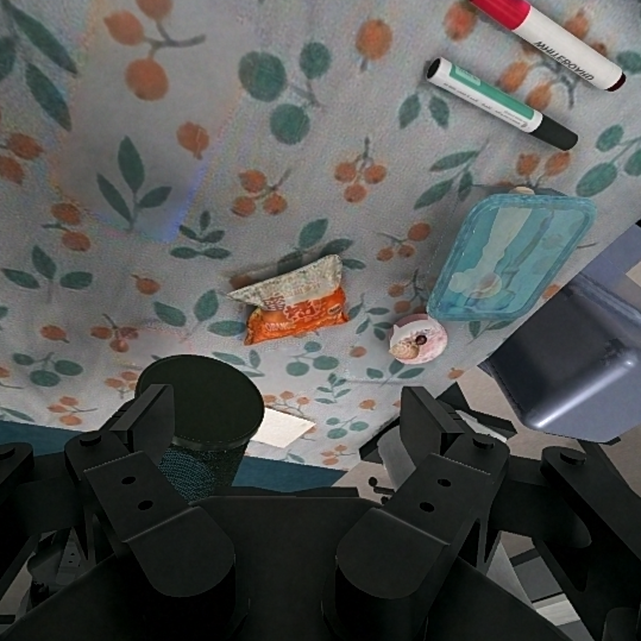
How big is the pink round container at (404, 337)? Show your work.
Actual size ≈ 6.6 cm
Opposite edges: (388, 338), (447, 338)
Size in pixels = 447 - 388 = 59 px
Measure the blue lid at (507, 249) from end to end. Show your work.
Actual size ≈ 14.2 cm
Opposite edges: (456, 320), (547, 195)
Size in pixels = √((547 - 456)² + (320 - 195)²) = 155 px
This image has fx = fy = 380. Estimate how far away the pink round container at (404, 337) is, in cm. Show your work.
Distance from the camera = focal length · actual size / size in pixels = 380 · 6.6 / 59 = 42.5 cm
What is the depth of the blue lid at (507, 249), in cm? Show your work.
Distance from the camera = focal length · actual size / size in pixels = 380 · 14.2 / 155 = 34.8 cm
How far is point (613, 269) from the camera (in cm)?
73.5
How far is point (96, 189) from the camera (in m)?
0.327
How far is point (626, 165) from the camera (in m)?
0.351
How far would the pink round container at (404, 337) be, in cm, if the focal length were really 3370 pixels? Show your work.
Distance from the camera = focal length · actual size / size in pixels = 3370 · 6.6 / 59 = 377.0 cm
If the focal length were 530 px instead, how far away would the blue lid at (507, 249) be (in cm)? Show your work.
Distance from the camera = focal length · actual size / size in pixels = 530 · 14.2 / 155 = 48.6 cm
